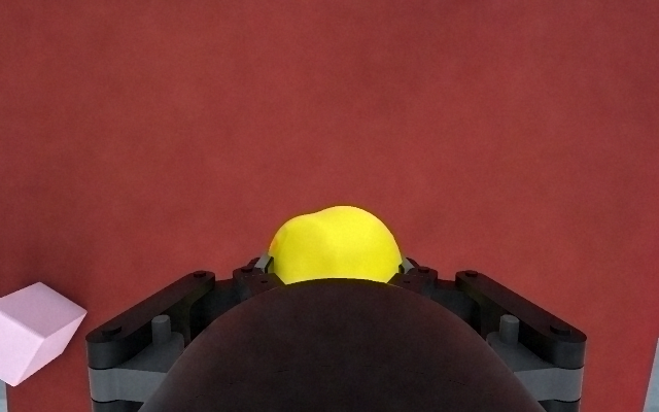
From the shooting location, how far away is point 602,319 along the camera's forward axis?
0.314 metres

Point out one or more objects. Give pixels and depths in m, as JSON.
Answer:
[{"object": "pink cube", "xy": [24, 313], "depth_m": 0.275}]

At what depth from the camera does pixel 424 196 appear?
0.301 metres

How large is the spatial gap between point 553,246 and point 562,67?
0.492ft

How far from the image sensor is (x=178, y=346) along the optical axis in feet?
0.339

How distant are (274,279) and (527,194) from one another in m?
0.261

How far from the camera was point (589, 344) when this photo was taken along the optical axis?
317 millimetres

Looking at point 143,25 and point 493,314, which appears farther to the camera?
point 143,25

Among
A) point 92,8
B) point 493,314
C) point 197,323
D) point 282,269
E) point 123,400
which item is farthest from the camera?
point 92,8

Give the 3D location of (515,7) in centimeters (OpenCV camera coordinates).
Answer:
(14.9, -15.9, 28.0)

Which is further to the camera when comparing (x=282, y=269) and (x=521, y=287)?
(x=521, y=287)

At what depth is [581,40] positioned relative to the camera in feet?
0.930

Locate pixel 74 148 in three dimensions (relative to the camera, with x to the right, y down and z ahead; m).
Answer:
(-0.216, -0.048, 0.297)

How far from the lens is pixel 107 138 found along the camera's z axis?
0.296m

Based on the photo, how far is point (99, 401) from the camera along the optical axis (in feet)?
0.305

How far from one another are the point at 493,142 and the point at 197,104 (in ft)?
0.821

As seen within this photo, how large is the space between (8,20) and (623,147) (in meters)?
0.517

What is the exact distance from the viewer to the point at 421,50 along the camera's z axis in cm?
28.5
